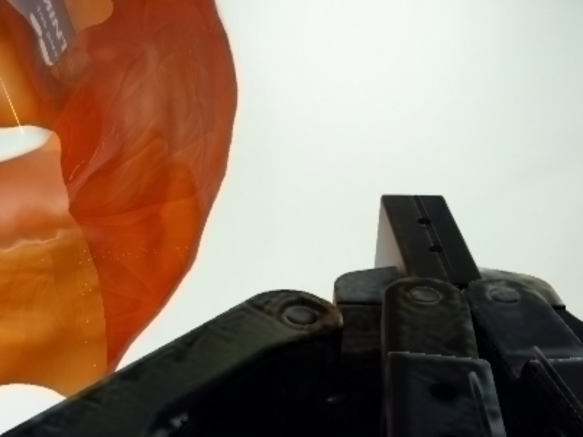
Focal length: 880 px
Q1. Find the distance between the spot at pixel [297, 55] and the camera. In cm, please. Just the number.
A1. 40.0

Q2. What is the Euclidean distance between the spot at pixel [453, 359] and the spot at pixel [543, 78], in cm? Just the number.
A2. 32.9

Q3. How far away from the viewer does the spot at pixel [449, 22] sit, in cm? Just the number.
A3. 39.6

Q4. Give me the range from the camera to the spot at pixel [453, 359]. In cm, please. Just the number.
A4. 10.4

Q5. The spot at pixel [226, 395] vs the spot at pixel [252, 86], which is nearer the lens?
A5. spot at pixel [226, 395]

